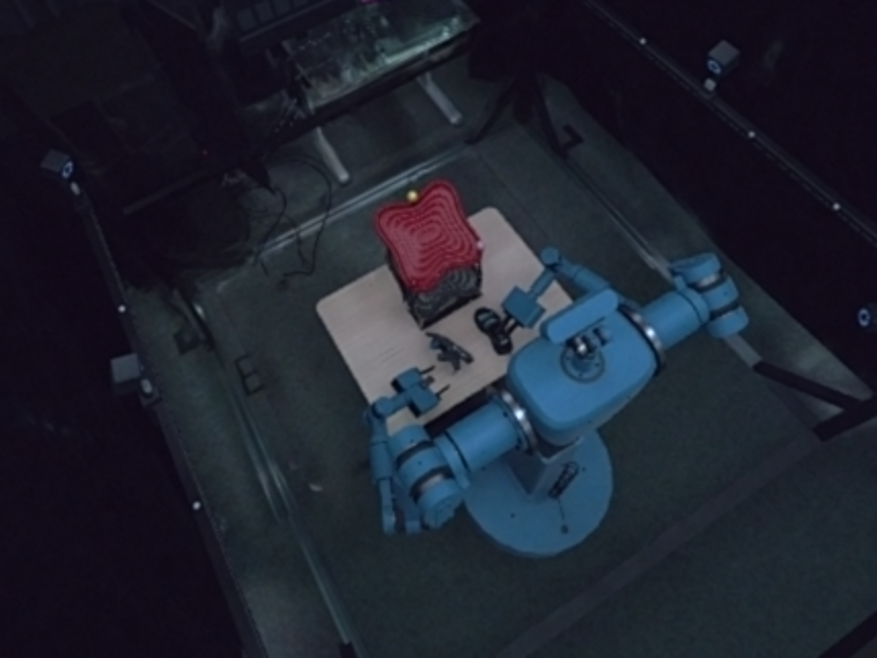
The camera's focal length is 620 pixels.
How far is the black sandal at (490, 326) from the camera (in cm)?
217.6
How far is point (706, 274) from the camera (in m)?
1.386
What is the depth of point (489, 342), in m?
2.158
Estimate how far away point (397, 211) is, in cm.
194.6
